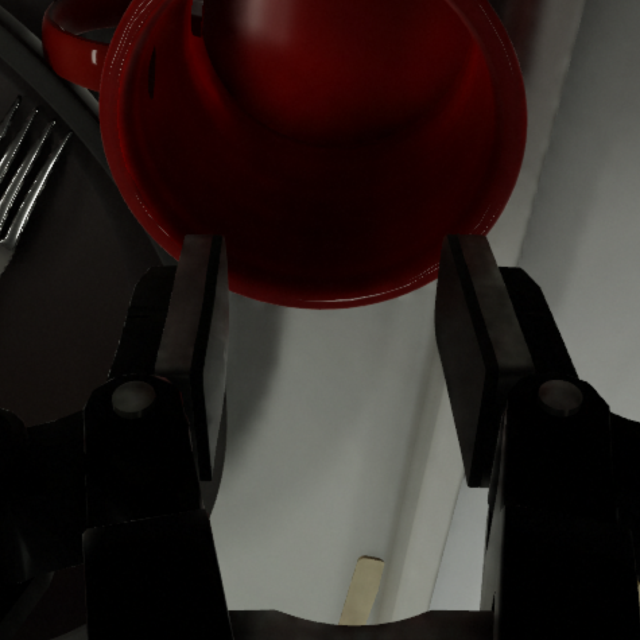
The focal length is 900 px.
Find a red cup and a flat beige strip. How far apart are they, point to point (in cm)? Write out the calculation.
Red cup: pixel (306, 59), depth ≈ 26.2 cm
Flat beige strip: pixel (356, 604), depth ≈ 38.8 cm
Difference in the image plane ≈ 21.4 cm
Depth difference = 38.8 - 26.2 = 12.6 cm
Distance = sqrt(difference in the image plane^2 + depth difference^2) = sqrt(21.4^2 + 12.6^2) = 24.8 cm
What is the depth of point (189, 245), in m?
0.143
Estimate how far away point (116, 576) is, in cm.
8.2
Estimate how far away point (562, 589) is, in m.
0.082
